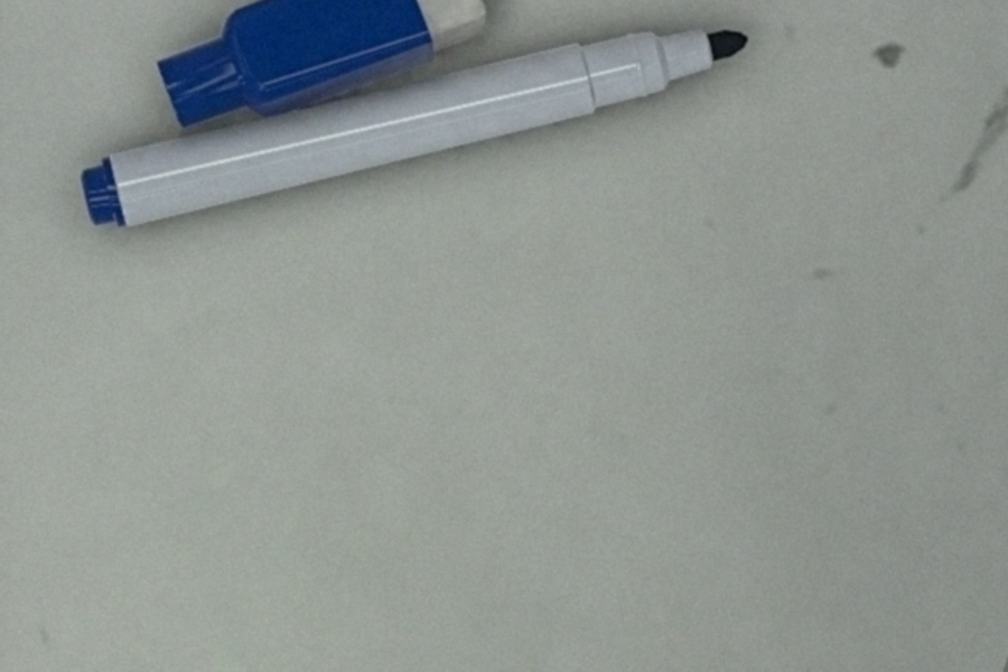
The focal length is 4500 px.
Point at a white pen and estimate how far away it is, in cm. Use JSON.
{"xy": [584, 83], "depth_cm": 56.6}
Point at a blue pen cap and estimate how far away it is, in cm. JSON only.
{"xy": [316, 19], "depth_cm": 56.2}
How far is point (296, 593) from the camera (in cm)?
55.9
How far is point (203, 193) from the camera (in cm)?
56.3
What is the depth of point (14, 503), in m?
0.561
